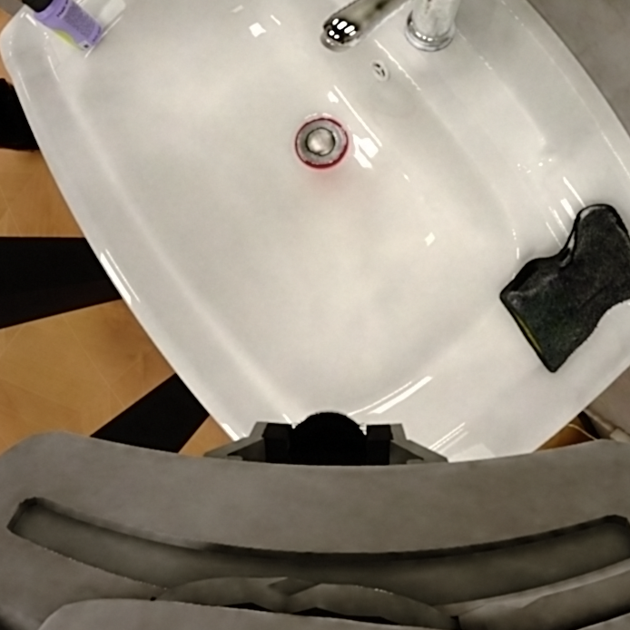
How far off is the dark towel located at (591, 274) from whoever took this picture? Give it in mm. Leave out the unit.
306
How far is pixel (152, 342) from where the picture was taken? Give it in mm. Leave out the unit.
1223
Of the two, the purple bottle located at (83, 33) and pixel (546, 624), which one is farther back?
purple bottle located at (83, 33)
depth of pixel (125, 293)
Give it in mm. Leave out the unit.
363
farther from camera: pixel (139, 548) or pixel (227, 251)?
pixel (227, 251)
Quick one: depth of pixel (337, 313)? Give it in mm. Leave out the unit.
461
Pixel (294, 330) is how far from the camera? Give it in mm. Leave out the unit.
440
